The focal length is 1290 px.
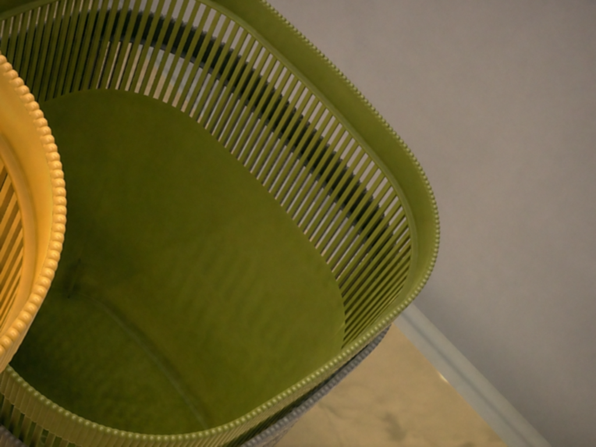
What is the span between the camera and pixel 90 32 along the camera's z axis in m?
0.698

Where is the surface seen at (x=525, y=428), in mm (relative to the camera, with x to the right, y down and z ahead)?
(181, 163, 1026)

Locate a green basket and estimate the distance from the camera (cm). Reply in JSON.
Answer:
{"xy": [190, 327], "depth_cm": 84.3}

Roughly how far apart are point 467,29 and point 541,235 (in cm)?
15.9

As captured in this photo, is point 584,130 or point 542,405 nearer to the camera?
point 584,130

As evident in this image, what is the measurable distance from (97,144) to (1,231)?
1.381 ft

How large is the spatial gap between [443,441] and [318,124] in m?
0.269

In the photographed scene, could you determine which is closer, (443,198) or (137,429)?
(137,429)

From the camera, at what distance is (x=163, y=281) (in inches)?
33.11

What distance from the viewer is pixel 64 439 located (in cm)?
52.3

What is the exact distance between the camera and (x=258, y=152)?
73.1 centimetres

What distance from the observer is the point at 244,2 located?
685 millimetres

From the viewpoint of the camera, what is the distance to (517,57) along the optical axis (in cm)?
87.0

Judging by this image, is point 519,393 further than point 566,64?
Yes

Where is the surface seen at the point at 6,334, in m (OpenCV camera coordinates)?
(-0.068, 0.026, 0.300)

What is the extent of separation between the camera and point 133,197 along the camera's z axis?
81.3 centimetres

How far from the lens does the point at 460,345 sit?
1.044 m

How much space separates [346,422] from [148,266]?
21.6cm
